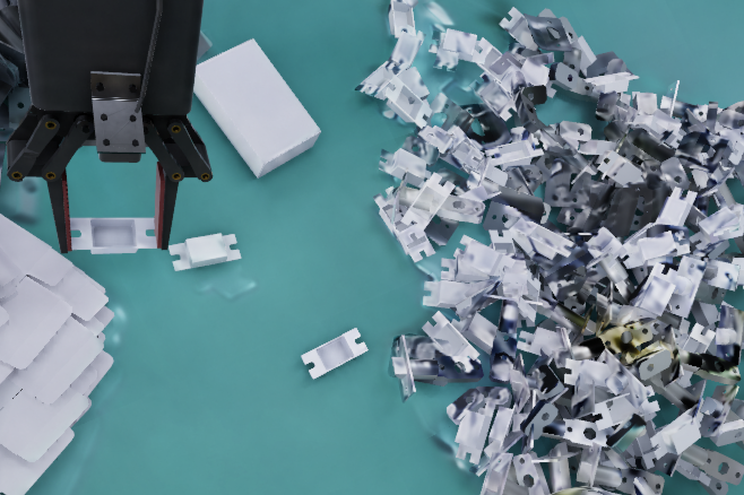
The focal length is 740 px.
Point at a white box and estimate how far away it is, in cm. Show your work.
Pixel: (269, 118)
Edge pixels: (216, 55), (291, 158)
Apparent size = √((291 - 216)² + (158 - 55)²) = 127 px
True size ≈ 11.5 cm
Distance from the camera = focal length × true size / apparent size = 740 × 11.5 / 127 = 67.0 cm
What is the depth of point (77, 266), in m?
0.639
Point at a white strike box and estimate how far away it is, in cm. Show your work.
Pixel: (102, 241)
Edge pixels: (113, 218), (113, 252)
Apparent size = 252 - 218 = 34 px
True size ≈ 2.7 cm
Distance from the camera = focal length × true size / apparent size = 740 × 2.7 / 34 = 58.8 cm
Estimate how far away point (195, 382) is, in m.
0.653
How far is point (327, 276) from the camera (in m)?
0.721
